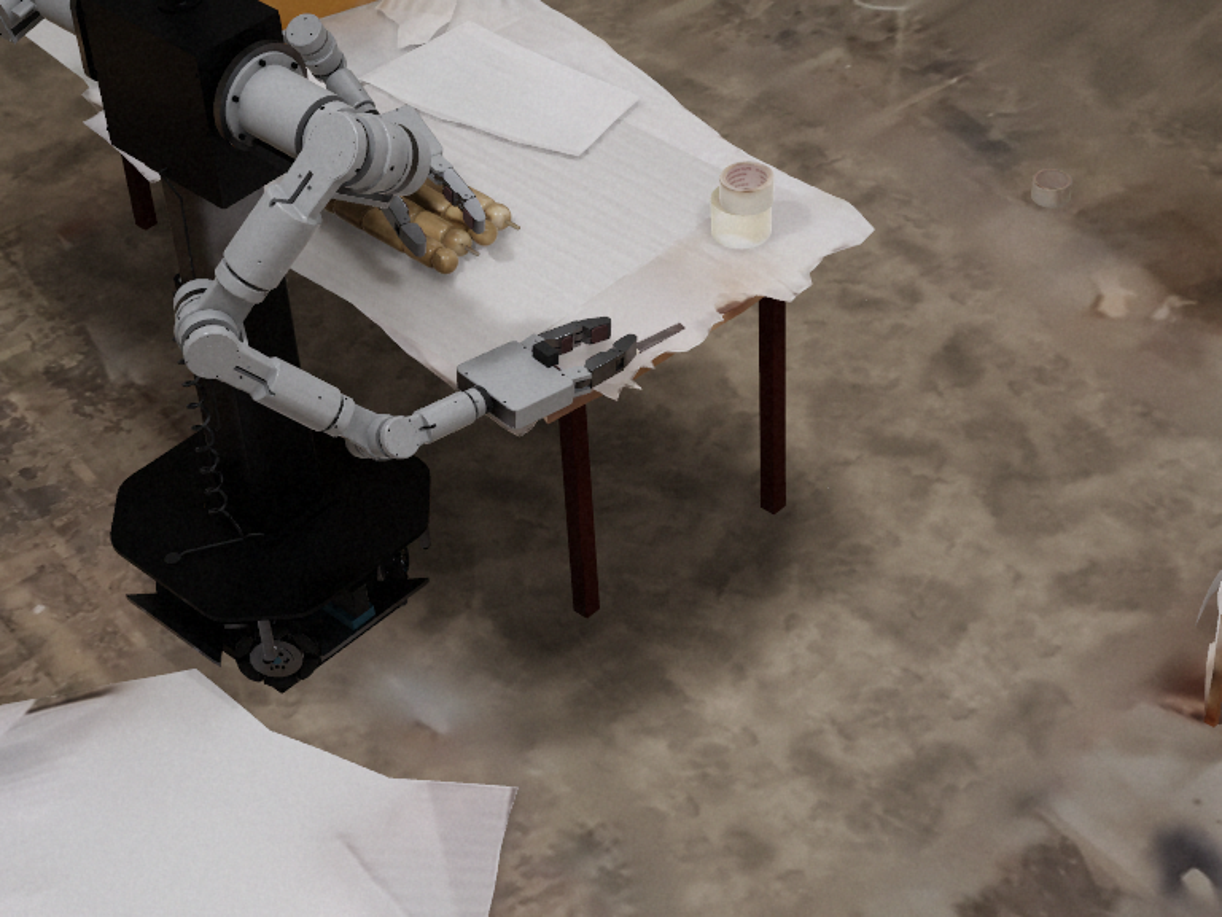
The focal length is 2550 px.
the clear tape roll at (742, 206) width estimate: 0.09m
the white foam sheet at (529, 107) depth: 4.73m
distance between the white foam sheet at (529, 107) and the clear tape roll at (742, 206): 0.59m
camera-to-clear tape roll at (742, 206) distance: 4.33m
